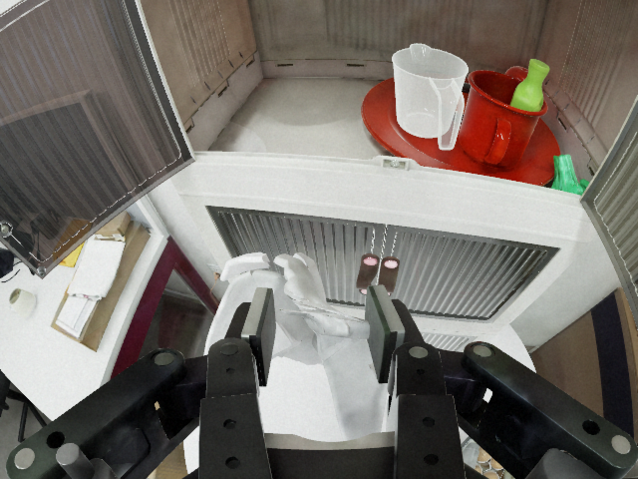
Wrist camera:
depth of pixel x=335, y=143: 34.1 centimeters
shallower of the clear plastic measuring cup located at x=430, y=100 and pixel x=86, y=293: the clear plastic measuring cup located at x=430, y=100
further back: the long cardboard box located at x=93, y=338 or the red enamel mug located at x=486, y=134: the long cardboard box
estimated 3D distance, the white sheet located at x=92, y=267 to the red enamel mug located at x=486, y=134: 105.2 centimeters
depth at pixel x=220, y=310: 14.8 centimeters
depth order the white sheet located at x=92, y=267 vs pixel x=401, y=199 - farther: the white sheet located at x=92, y=267
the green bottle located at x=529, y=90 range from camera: 22.2 centimeters
